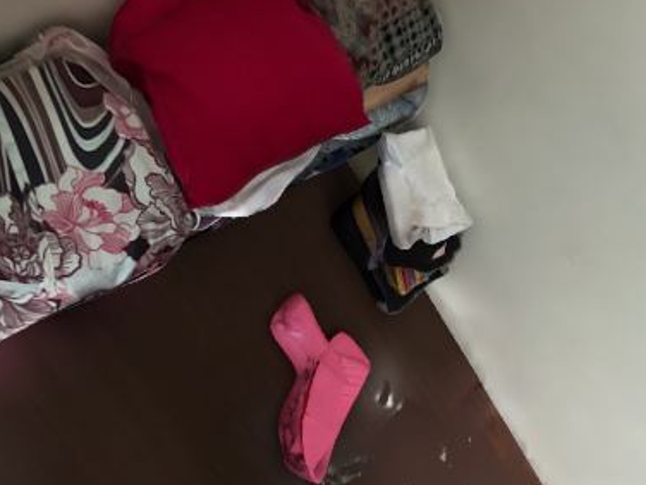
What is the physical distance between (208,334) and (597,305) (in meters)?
0.629

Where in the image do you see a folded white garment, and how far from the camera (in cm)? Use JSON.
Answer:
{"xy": [430, 200], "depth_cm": 83.2}

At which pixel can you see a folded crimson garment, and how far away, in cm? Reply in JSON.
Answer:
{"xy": [243, 35], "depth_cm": 54.0}

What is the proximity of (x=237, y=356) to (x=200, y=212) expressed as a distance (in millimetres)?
299

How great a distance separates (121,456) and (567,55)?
31.58 inches

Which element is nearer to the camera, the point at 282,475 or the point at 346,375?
the point at 282,475

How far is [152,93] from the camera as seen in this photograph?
0.510 metres

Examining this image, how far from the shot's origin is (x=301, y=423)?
80.6 centimetres

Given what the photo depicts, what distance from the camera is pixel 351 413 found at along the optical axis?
899 mm

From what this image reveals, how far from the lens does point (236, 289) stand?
0.845 metres

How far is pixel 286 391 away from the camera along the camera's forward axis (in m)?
0.844

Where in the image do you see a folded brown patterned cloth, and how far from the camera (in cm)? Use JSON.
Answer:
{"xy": [380, 31], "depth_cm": 71.5}

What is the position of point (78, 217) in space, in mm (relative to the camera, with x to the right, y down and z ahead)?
(-213, -21, 470)

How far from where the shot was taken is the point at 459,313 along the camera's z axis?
1.076m

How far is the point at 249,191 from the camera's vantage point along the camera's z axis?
25.08 inches

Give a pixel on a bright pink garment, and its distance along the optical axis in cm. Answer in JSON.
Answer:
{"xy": [318, 415], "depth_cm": 82.3}

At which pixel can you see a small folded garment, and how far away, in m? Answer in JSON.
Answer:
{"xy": [397, 277], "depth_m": 0.916}

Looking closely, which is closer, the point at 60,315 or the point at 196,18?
the point at 196,18

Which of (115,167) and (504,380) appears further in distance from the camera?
(504,380)

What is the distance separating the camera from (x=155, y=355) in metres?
0.751

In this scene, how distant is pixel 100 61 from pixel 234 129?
13.5 centimetres

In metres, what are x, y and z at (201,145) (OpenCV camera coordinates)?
(-0.113, -0.090, 0.501)
